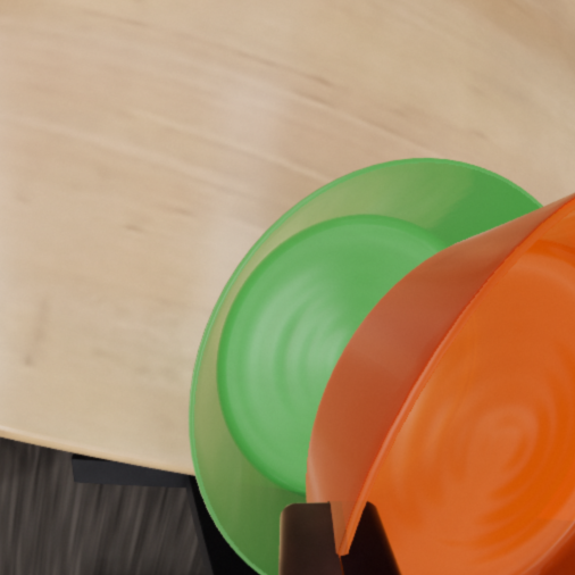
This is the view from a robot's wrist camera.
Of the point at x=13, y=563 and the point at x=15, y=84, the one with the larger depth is the point at x=13, y=563.
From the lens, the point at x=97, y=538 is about 44.8 inches away.
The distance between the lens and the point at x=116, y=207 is 5.6 inches.
